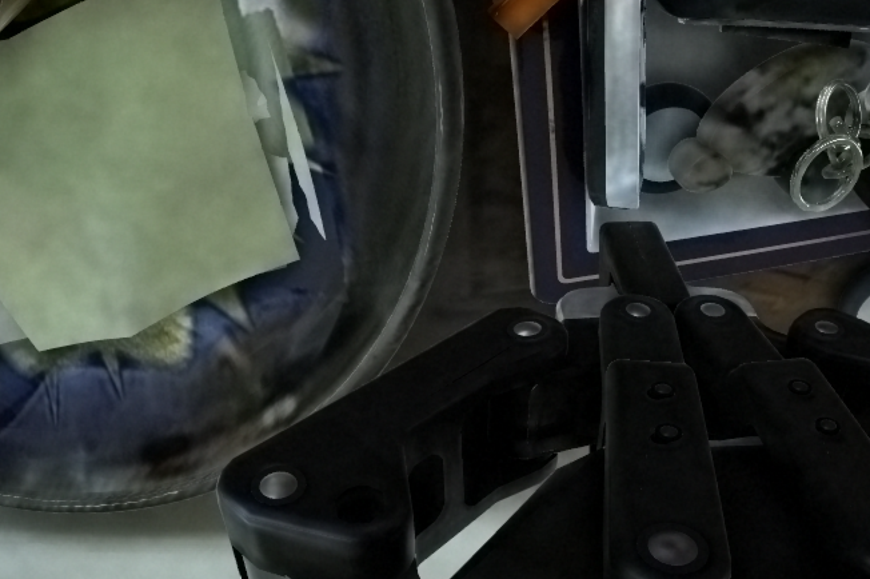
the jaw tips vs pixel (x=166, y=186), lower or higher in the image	lower
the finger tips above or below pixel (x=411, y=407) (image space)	above
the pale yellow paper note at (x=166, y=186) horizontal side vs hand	left
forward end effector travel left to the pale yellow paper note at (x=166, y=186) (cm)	5
